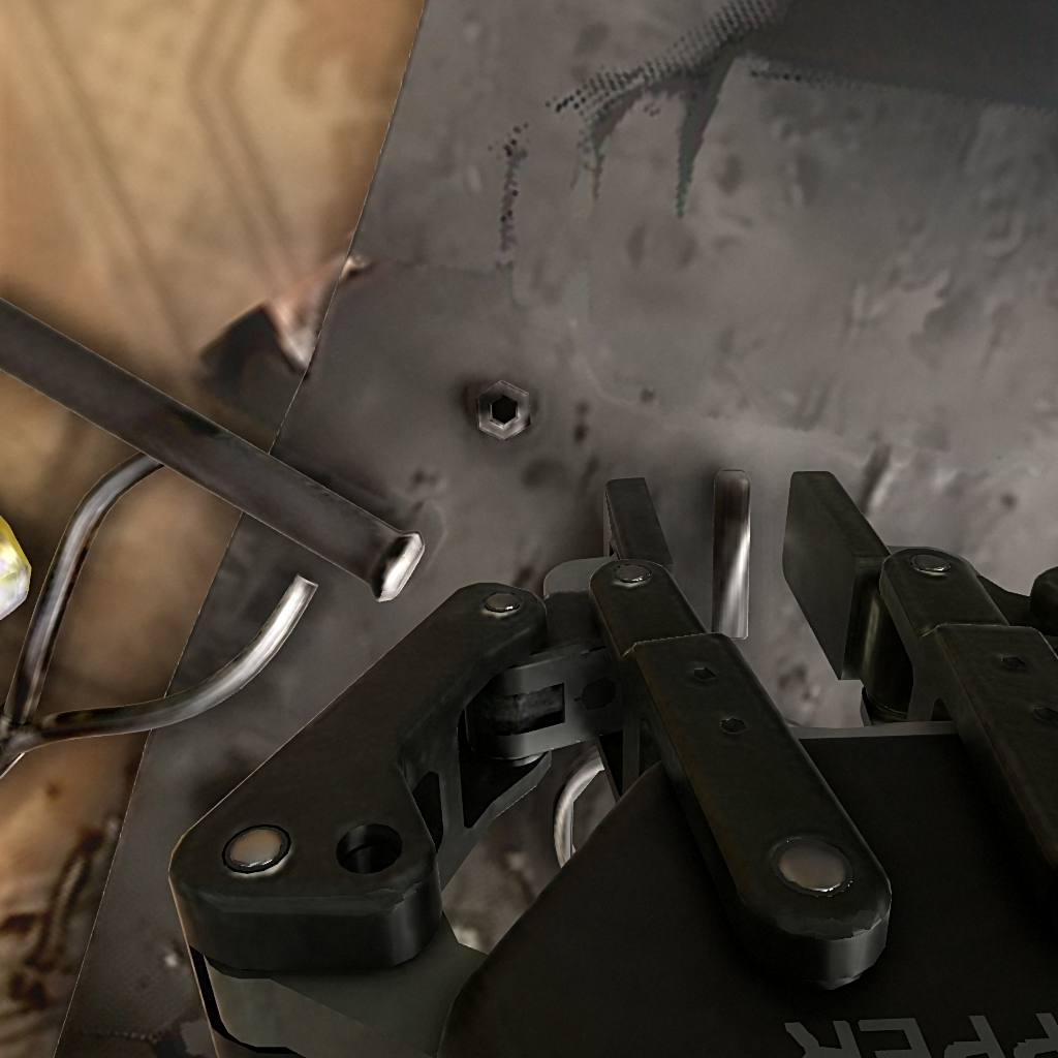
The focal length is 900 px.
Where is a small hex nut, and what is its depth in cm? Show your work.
Location: (500, 387)
Edge pixels: (501, 380), (505, 440)
Apparent span = √((505 - 501)² + (440 - 380)²) = 60 px
Real span ≈ 1.2 cm
Distance from the camera = focal length × real span / apparent span = 900 × 1.2 / 60 = 18.0 cm
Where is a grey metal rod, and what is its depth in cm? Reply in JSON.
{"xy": [726, 565], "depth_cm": 17.6}
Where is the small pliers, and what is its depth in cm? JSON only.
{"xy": [97, 720], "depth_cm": 18.5}
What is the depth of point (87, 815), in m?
0.202
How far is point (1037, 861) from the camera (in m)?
0.074
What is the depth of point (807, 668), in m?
0.190
